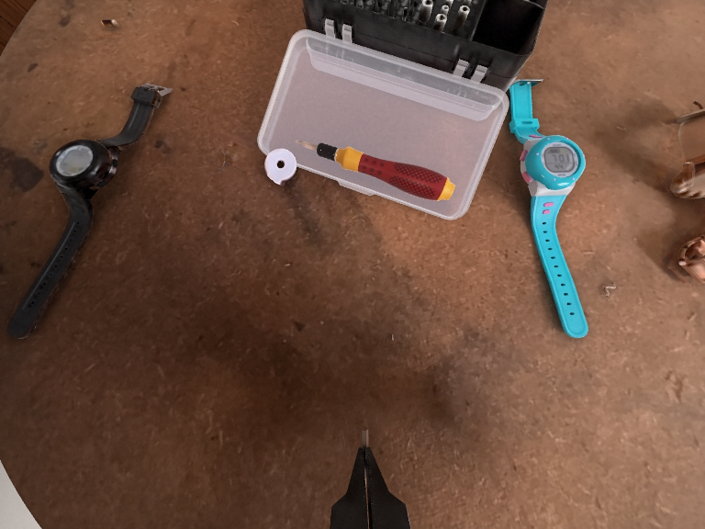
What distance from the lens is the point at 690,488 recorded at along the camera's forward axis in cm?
13.5

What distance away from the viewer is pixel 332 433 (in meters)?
0.140

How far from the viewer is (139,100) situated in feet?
0.586

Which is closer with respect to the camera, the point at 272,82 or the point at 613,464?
the point at 613,464

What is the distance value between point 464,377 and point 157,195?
266mm

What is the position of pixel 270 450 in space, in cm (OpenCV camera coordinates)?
(-5.3, 11.9, 13.8)

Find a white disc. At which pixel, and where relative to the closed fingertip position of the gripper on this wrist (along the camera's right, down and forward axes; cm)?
[280, 155], offset (-6.1, -18.2, 4.5)

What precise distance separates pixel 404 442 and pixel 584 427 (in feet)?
0.389

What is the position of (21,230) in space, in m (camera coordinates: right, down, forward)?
(-0.253, -0.026, 0.164)

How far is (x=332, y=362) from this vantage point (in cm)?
14.8

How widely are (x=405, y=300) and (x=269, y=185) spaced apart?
0.453 feet

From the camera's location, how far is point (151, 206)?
0.168 metres

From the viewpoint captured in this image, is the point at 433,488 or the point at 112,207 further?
the point at 112,207

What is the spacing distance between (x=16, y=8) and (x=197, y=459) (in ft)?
2.882

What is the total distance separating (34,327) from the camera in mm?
149

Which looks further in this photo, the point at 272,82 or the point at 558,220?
the point at 272,82

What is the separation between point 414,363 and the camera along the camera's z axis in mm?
148

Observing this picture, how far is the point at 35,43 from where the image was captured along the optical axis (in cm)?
19.6

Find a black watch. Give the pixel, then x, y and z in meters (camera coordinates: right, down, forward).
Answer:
(82, 169), at (-0.190, -0.067, 0.151)

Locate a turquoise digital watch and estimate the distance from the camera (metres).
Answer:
(549, 182), 0.148 metres
